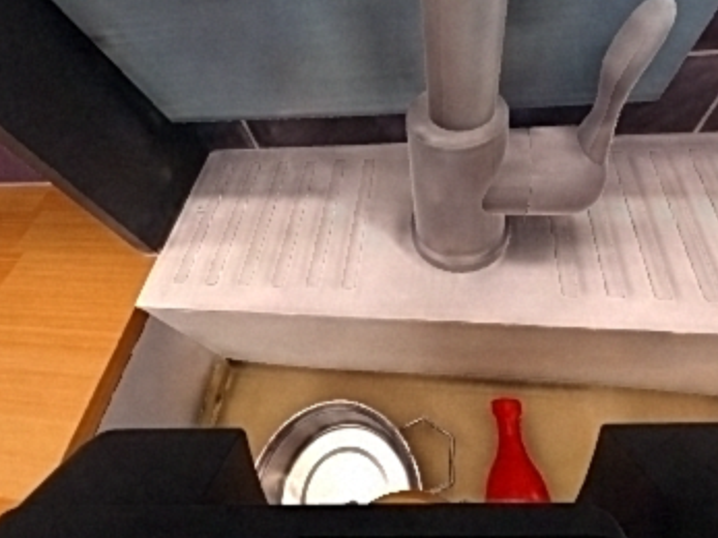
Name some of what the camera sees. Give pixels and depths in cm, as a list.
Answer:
- red bottle [507, 476]: 19.5 cm
- grey faucet [557, 162]: 13.1 cm

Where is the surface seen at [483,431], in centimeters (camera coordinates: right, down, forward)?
(7.6, 9.4, 23.4)

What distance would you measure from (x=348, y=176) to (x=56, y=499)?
0.660 ft

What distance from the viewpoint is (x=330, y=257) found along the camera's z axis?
20.1 cm

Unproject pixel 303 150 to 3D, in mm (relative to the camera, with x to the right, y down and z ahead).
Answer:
(-34, -80, 244)

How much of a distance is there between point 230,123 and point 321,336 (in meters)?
0.141

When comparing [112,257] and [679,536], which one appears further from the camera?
[112,257]

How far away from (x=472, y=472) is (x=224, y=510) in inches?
8.79

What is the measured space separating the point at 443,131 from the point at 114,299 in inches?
7.57

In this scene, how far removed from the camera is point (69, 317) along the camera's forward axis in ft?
0.710

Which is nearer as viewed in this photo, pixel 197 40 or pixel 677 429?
pixel 677 429

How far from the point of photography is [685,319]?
0.150 metres

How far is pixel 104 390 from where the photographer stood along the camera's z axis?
0.197 meters

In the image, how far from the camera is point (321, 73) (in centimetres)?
15.6

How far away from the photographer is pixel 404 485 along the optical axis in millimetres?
233

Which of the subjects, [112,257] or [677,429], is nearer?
[677,429]

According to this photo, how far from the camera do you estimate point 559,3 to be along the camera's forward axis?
11.7 centimetres

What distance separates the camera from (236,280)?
0.206 m
